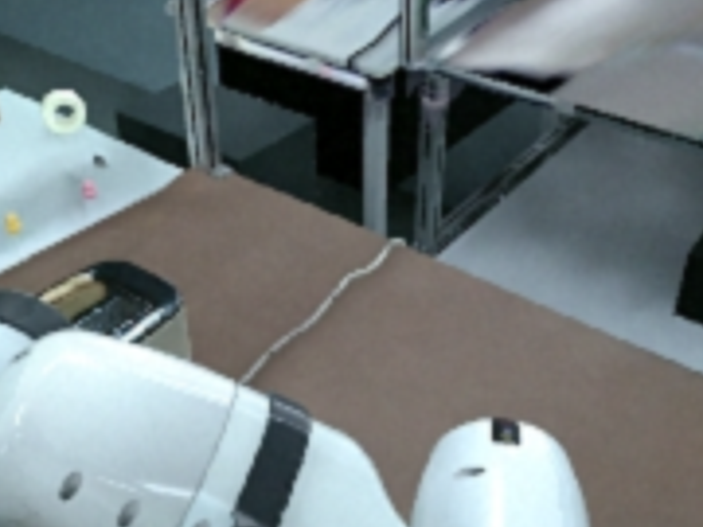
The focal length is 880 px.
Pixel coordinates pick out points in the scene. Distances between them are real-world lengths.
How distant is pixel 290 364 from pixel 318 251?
0.876 ft

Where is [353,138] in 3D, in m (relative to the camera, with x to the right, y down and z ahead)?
(0.007, -0.336, 2.312)

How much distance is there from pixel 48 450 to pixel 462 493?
9.21 inches

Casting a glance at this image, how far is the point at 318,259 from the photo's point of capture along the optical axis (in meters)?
1.408

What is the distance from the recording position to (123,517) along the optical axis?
1.418 feet

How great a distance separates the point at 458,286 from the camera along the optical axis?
53.03 inches

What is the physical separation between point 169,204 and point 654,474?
35.63 inches

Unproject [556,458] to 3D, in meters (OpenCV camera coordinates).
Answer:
(0.127, 0.119, 0.553)

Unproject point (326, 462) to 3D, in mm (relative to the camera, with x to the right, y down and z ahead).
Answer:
(-12, 100, 456)

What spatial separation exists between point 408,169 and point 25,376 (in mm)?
2047

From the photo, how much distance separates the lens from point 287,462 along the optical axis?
44.0 cm

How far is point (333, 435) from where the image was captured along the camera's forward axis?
1.576ft

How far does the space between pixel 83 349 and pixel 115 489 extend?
0.071m

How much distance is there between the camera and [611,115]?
6.110 feet

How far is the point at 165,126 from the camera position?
204.5 cm

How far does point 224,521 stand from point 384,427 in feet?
2.305

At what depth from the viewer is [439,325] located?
4.179 feet

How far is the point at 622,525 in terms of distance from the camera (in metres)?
0.997
